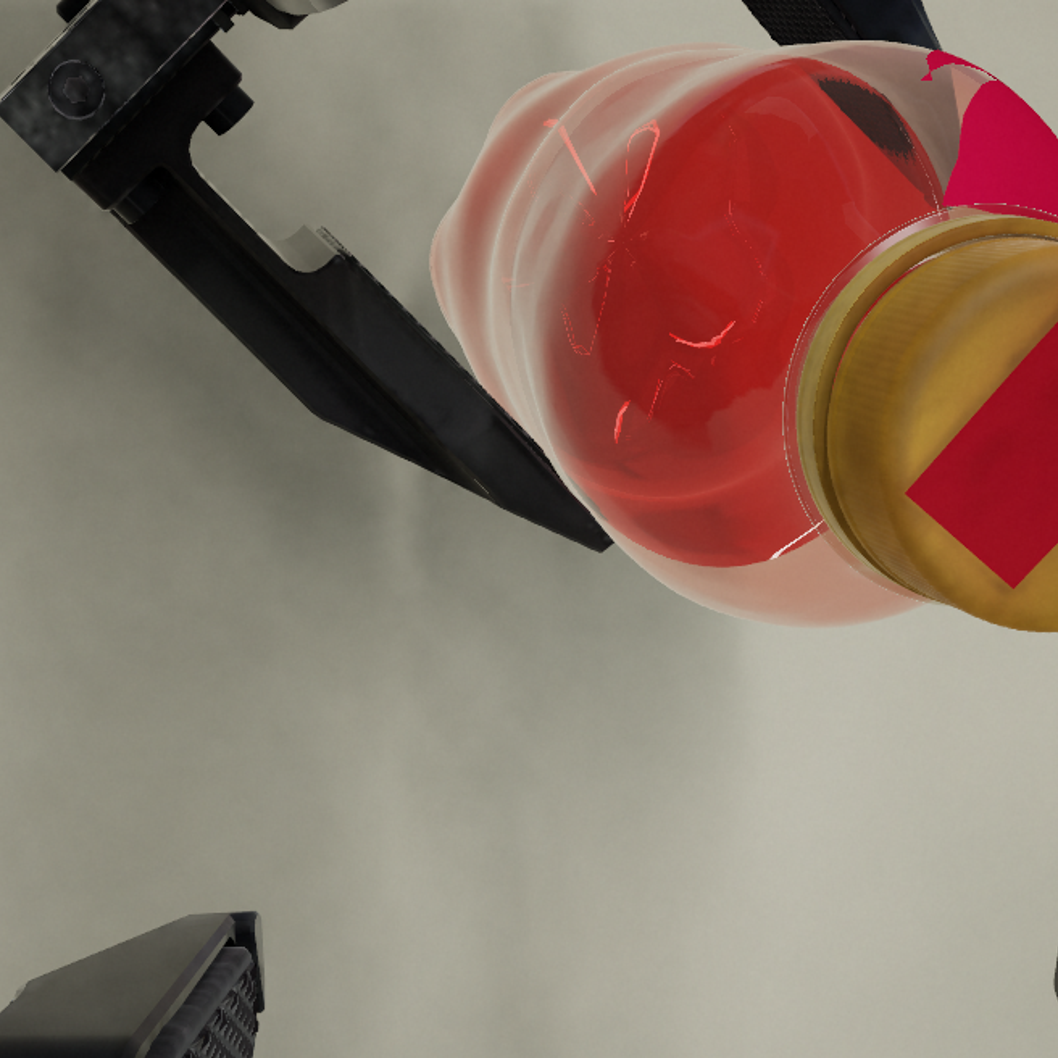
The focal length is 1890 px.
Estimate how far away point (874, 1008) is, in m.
0.322
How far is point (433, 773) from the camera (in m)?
0.295
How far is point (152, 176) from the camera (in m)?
0.205
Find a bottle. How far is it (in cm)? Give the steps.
Pixel: (691, 333)
Edges: (633, 559), (852, 40)
Size in pixels = √((852 − 633)² + (559 − 40)²) = 563 px
True size ≈ 5.4 cm
Depth = focal length × true size ÷ size in pixels = 1890 × 5.4 ÷ 563 = 18.1 cm
